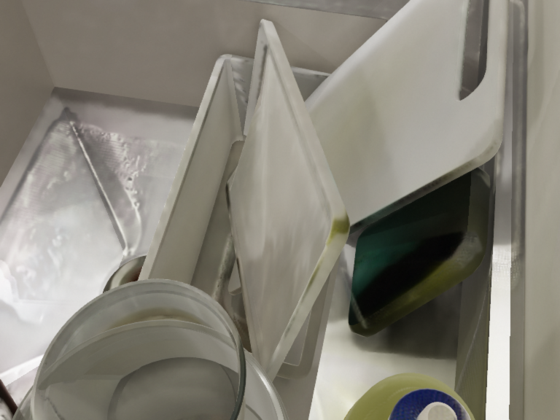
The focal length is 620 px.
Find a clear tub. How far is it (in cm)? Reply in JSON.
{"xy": [127, 350], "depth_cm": 50.0}
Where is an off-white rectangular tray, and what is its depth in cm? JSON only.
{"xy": [284, 275], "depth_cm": 50.1}
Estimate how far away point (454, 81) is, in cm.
44.1
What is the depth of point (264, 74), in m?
0.689
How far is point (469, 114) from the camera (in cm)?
40.4
